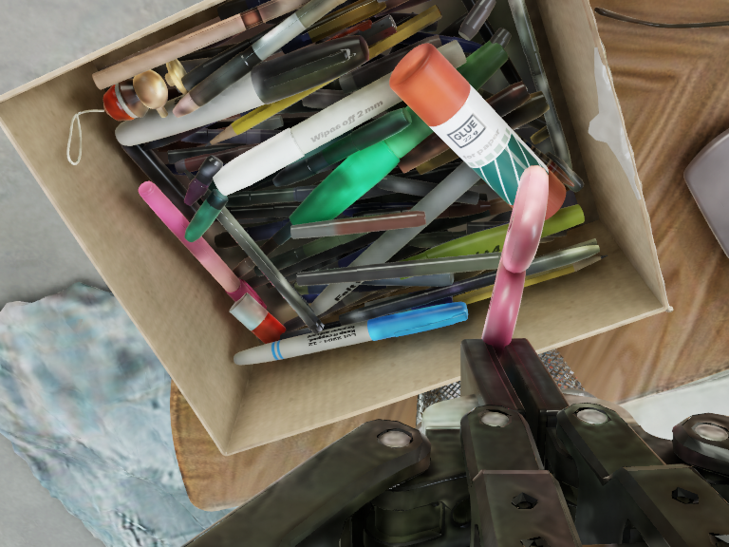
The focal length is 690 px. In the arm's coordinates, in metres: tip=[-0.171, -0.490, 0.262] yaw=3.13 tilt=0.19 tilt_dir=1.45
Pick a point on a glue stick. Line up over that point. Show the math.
Glue stick: pixel (498, 162)
Going straight down, the gripper lands at: (429, 142)
Offset right in the picture ≈ 0.031 m
Offset up in the picture ≈ -0.005 m
Picture right, in the arm's axes = (cos(yaw), sin(yaw)) = (cos(3.13), sin(3.13)) = (-1.000, 0.012)
Picture up, in the arm's axes = (-sin(yaw), cos(yaw)) = (-0.012, -1.000)
Move = offset right × picture right + offset up × picture up = 0.031 × (-1.000, 0.012) + (-0.005) × (-0.012, -1.000) = (-0.031, 0.005) m
Target = tip + move = (-0.171, -0.490) + (-0.031, 0.005) = (-0.202, -0.485) m
Length of the move = √((-0.031)² + 0.005²) = 0.031 m
Lined up already (within 0.02 m)? 0.031 ≥ 0.02, so no
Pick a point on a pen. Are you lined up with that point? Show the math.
Pen: pixel (193, 103)
Going straight down, the gripper lands at: (429, 142)
Offset right in the picture ≈ -0.109 m
Offset up in the picture ≈ 0.024 m
Picture right, in the arm's axes = (cos(yaw), sin(yaw)) = (cos(3.13), sin(3.13)) = (-1.000, 0.012)
Picture up, in the arm's axes = (-sin(yaw), cos(yaw)) = (-0.012, -1.000)
Move = offset right × picture right + offset up × picture up = -0.109 × (-1.000, 0.012) + 0.024 × (-0.012, -1.000) = (0.109, -0.025) m
Target = tip + move = (-0.171, -0.490) + (0.109, -0.025) = (-0.062, -0.515) m
Length of the move = √(0.109² + (-0.025)²) = 0.112 m
Lined up (within 0.02 m)? 0.112 ≥ 0.02, so no
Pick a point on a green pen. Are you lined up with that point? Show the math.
Green pen: pixel (360, 140)
Going straight down, the gripper lands at: (429, 142)
Offset right in the picture ≈ -0.034 m
Offset up in the picture ≈ 0.003 m
Picture right, in the arm's axes = (cos(yaw), sin(yaw)) = (cos(3.13), sin(3.13)) = (-1.000, 0.012)
Picture up, in the arm's axes = (-sin(yaw), cos(yaw)) = (-0.012, -1.000)
Move = offset right × picture right + offset up × picture up = -0.034 × (-1.000, 0.012) + 0.003 × (-0.012, -1.000) = (0.034, -0.003) m
Target = tip + move = (-0.171, -0.490) + (0.034, -0.003) = (-0.137, -0.493) m
Length of the move = √(0.034² + (-0.003)²) = 0.034 m
Lined up (within 0.02 m)? 0.034 ≥ 0.02, so no
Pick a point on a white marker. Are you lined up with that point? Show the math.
White marker: pixel (347, 115)
Going straight down, the gripper lands at: (429, 142)
Offset right in the picture ≈ -0.039 m
Offset up in the picture ≈ 0.015 m
Picture right, in the arm's axes = (cos(yaw), sin(yaw)) = (cos(3.13), sin(3.13)) = (-1.000, 0.012)
Picture up, in the arm's axes = (-sin(yaw), cos(yaw)) = (-0.012, -1.000)
Move = offset right × picture right + offset up × picture up = -0.039 × (-1.000, 0.012) + 0.015 × (-0.012, -1.000) = (0.039, -0.015) m
Target = tip + move = (-0.171, -0.490) + (0.039, -0.015) = (-0.132, -0.505) m
Length of the move = √(0.039² + (-0.015)²) = 0.042 m
Lined up (within 0.02 m)? 0.042 ≥ 0.02, so no
